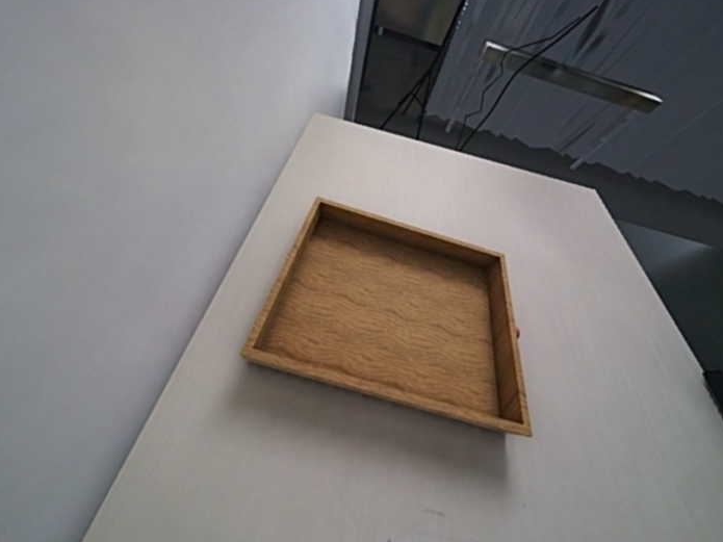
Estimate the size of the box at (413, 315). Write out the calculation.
Physical size: about 29.0 cm
Edge pixels: (277, 277), (517, 344)
Apparent size = sqrt((517 - 277)^2 + (344 - 277)^2) = 249 px
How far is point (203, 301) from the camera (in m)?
0.259
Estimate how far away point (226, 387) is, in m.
0.235
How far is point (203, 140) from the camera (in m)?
0.198
